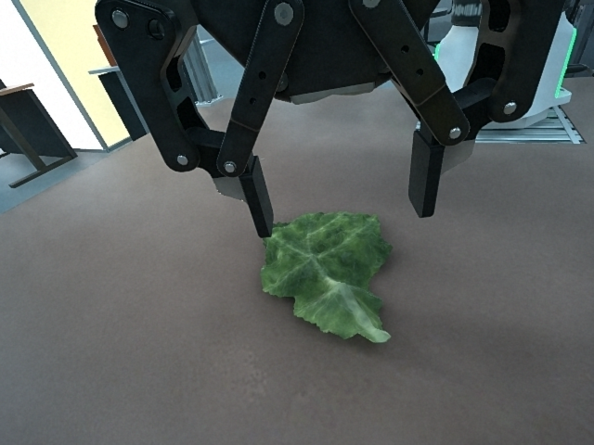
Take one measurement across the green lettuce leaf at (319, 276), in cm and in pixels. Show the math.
Real size ≈ 9.3 cm
Edge pixels: (260, 275), (372, 277)
Size in the image = sqrt((372 - 260)^2 + (277 - 275)^2) = 112 px
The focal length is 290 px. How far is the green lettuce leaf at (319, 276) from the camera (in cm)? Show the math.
Distance = focal length * real size / size in the image = 290 * 9.3 / 112 = 24.1 cm
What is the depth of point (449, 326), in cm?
19.7
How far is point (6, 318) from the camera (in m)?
0.275
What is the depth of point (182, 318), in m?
0.240
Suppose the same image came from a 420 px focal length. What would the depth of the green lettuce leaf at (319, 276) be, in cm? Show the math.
Distance = focal length * real size / size in the image = 420 * 9.3 / 112 = 34.9 cm
